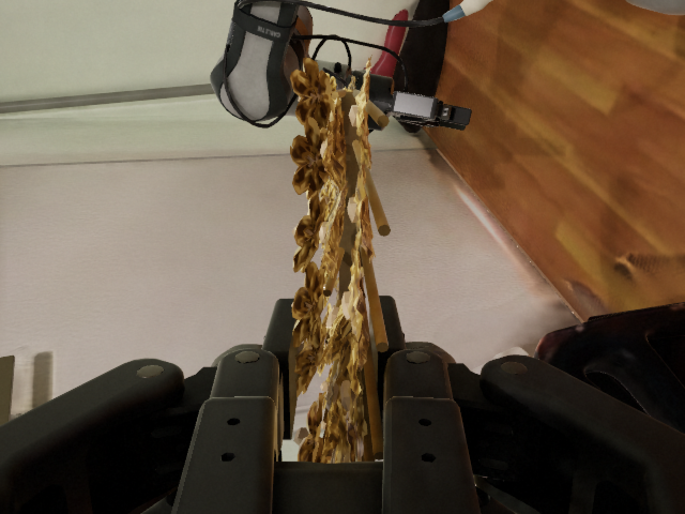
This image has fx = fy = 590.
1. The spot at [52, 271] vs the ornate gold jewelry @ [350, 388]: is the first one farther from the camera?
Yes
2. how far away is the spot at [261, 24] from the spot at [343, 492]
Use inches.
24.5 inches
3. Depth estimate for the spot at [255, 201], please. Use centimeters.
152.5 centimeters
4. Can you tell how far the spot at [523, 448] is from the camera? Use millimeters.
113 millimeters
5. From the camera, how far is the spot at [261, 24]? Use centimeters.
63.4 centimeters
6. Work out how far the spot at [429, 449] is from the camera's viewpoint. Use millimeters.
85 millimeters
